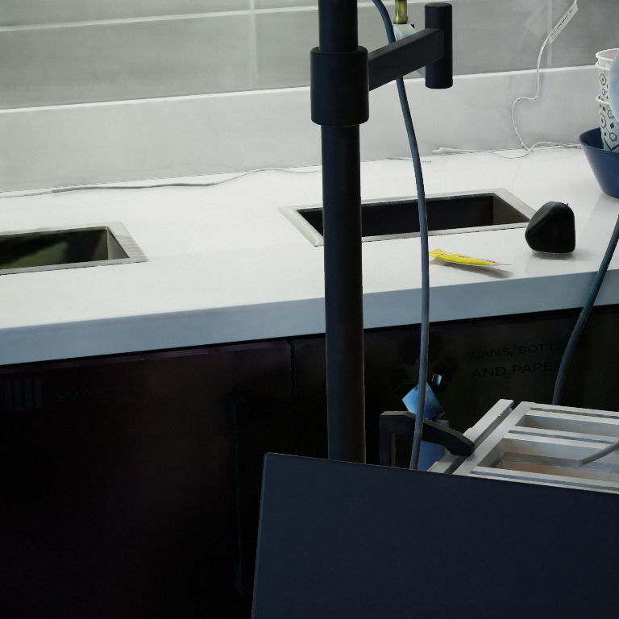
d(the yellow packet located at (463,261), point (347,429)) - 0.65m
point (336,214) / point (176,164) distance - 1.13m
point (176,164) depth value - 3.14m
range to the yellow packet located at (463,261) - 2.70m
